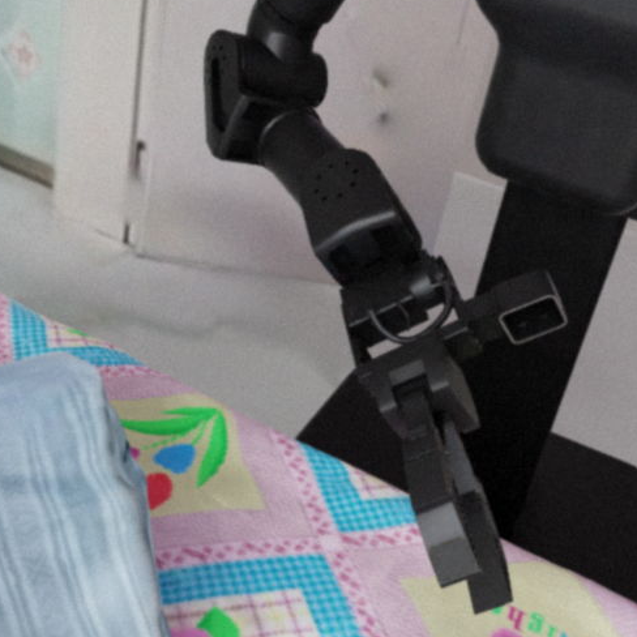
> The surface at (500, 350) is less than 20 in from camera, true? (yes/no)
no
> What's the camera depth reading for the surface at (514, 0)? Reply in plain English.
The depth at the surface at (514, 0) is 26.8 in.
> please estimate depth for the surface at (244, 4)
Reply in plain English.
The distance from the camera to the surface at (244, 4) is 79.2 in.
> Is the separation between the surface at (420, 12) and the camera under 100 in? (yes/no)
yes
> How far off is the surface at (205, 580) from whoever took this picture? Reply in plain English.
In camera coordinates, the surface at (205, 580) has a depth of 25.2 in.
